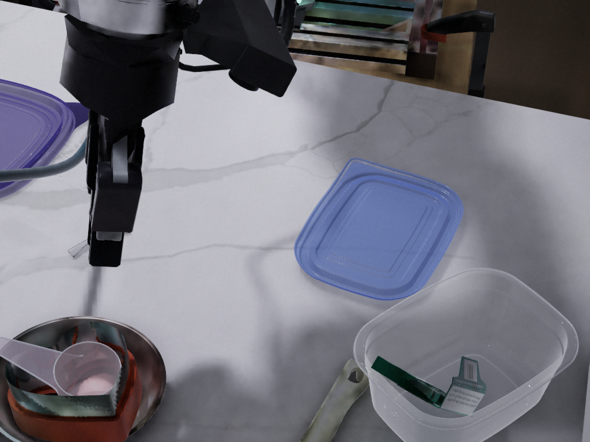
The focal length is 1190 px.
How far is the cream spoon located at (x=343, y=393) away from the blue lid located at (x=360, y=251)?
(a) 7 inches
(b) 23 inches
(c) 12 inches
(d) 3 inches
a
checking depth order, the surface at (x=458, y=69) or the green pack located at (x=473, y=395) nearer the camera?
(a) the green pack located at (x=473, y=395)
(b) the surface at (x=458, y=69)
a
So how far away from us is the cream spoon located at (x=343, y=393) in this picture?
(a) 63 inches
(b) 34 inches
(c) 114 inches
b
please estimate depth for the blue lid located at (x=360, y=251)
(a) 40 inches
(b) 7 inches
(c) 12 inches
(d) 22 inches
a
